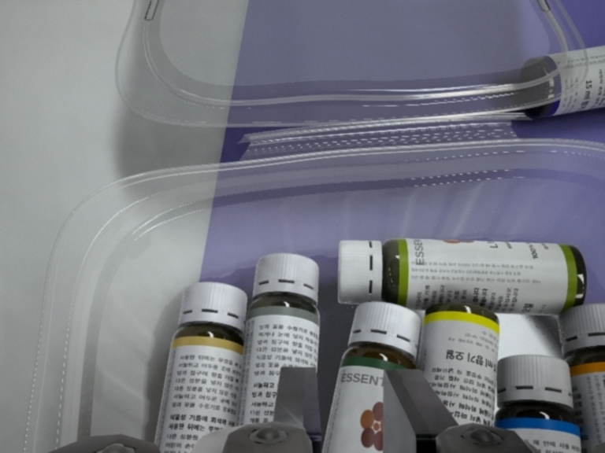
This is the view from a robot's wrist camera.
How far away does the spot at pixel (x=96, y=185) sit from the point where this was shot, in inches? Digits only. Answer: 9.7
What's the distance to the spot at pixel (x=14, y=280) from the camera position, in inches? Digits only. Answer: 9.0
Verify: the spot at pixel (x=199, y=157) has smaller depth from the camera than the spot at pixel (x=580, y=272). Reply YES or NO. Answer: NO
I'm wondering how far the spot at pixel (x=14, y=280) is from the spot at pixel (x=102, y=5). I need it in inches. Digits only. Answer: 5.6
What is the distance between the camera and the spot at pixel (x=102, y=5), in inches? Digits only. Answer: 11.5
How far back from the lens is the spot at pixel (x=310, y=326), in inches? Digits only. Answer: 7.5
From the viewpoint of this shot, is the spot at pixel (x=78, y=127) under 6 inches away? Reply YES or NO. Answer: NO
